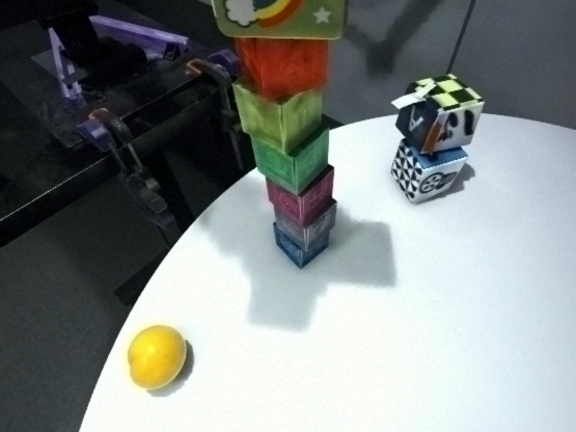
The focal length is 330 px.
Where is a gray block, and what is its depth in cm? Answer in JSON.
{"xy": [318, 230], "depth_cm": 39.9}
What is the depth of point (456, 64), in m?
1.161
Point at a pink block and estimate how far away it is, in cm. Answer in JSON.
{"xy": [314, 190], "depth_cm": 34.6}
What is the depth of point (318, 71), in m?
0.253
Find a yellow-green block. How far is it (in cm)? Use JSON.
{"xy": [291, 123], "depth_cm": 27.6}
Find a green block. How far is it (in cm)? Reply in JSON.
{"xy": [313, 149], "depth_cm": 31.3}
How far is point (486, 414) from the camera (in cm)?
34.1
